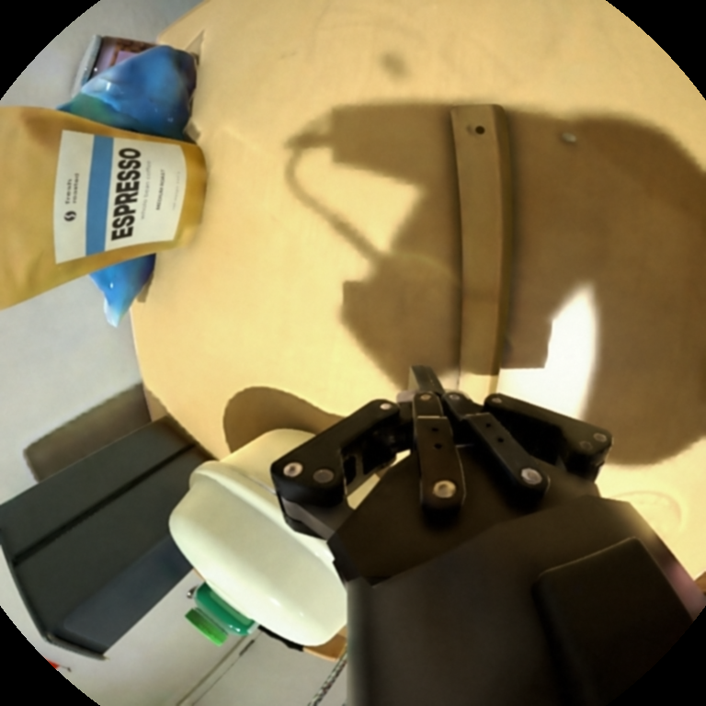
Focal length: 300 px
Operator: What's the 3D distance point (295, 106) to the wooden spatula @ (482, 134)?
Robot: 5.5 in
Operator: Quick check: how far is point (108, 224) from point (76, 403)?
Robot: 14.0 in
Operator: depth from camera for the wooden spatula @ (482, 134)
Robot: 4.8 in
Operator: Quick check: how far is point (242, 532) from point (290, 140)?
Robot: 10.8 in
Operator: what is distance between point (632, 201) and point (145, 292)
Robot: 20.0 in
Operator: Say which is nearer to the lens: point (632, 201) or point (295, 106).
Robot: point (632, 201)
